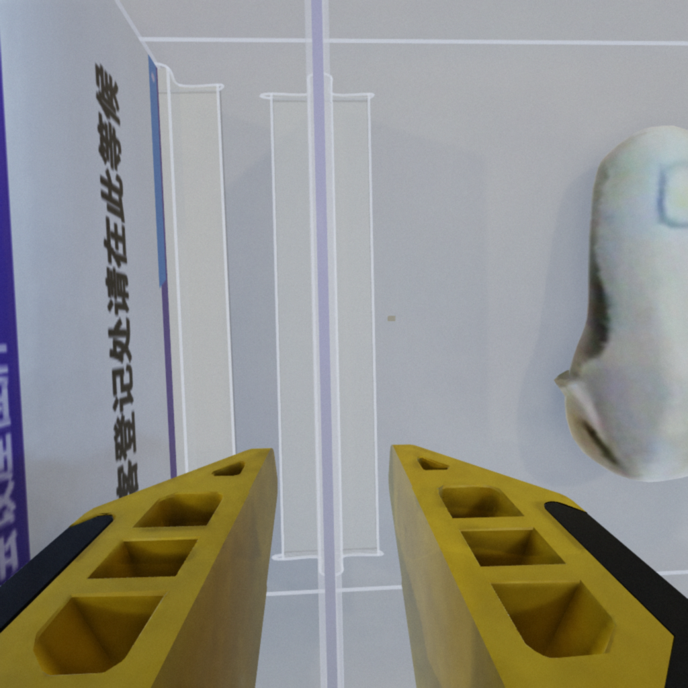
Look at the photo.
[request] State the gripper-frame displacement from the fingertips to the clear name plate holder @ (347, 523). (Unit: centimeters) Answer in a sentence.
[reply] Move 0.5 cm right, 8.6 cm down and 4.7 cm forward.
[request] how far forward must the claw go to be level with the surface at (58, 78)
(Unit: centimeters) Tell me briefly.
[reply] Around 4.9 cm to go.
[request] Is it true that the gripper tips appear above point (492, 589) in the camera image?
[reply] Yes.
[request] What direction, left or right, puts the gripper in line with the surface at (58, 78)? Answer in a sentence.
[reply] I'd say left.
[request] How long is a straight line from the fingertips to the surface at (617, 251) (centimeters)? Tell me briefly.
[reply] approx 13.8 cm
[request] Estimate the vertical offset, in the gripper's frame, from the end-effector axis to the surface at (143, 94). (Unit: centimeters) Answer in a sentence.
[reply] In the end effector's frame, the vertical correction needed to align with the surface at (143, 94) is 7.7 cm up.
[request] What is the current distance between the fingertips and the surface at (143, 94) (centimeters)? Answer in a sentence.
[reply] It measures 14.6 cm.
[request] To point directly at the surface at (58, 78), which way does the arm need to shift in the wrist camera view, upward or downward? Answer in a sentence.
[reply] Nudge it up.
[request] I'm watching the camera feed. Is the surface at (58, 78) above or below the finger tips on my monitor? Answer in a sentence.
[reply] The surface at (58, 78) appears above the finger tips in the image.
